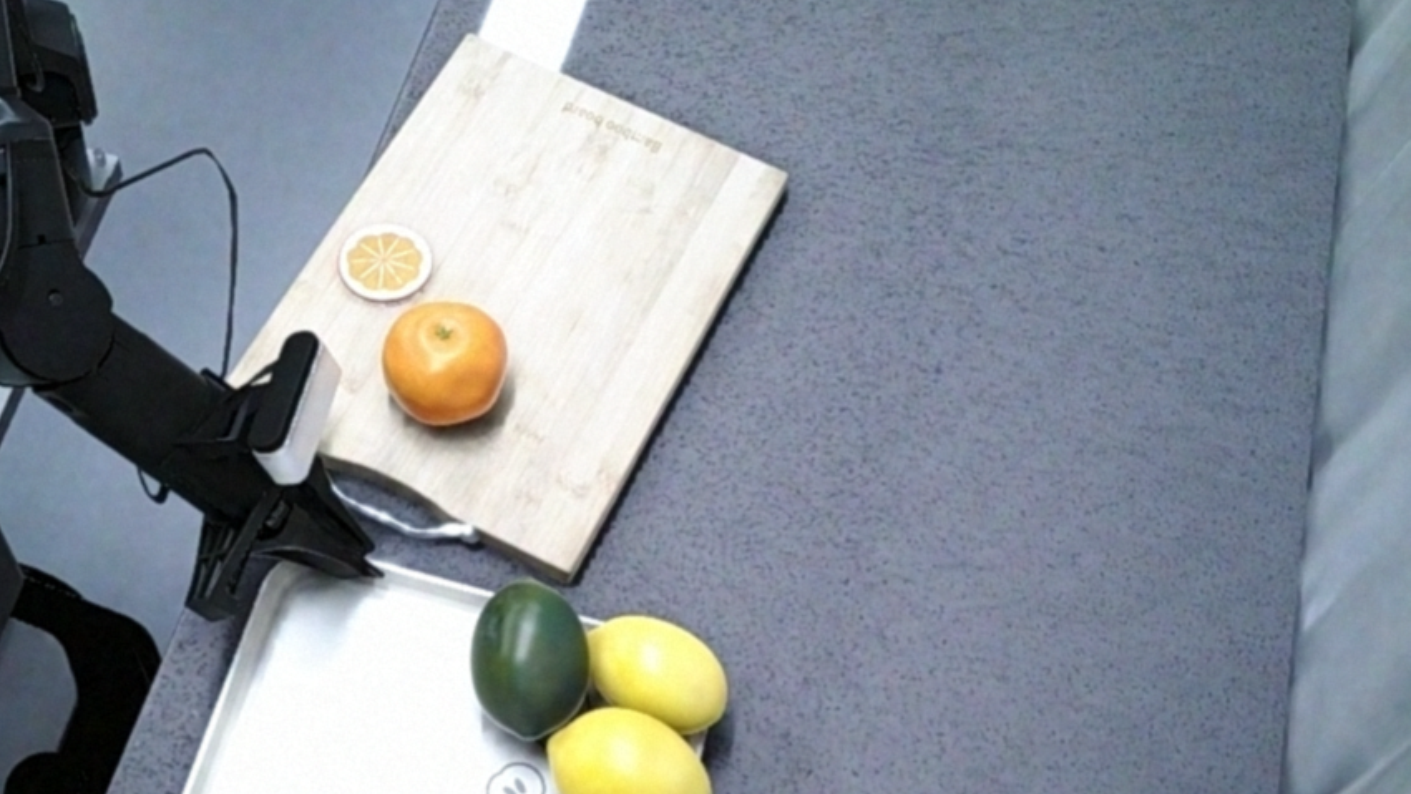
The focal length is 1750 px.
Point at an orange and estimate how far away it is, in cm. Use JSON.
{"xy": [440, 349], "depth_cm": 97.9}
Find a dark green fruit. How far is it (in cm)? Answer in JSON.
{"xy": [512, 630], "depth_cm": 91.2}
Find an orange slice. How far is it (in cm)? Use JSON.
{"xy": [392, 251], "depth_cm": 106.8}
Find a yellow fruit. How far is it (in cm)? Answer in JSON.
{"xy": [624, 668], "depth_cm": 91.9}
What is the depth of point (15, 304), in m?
0.811
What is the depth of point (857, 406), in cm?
106.9
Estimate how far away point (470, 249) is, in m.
1.078
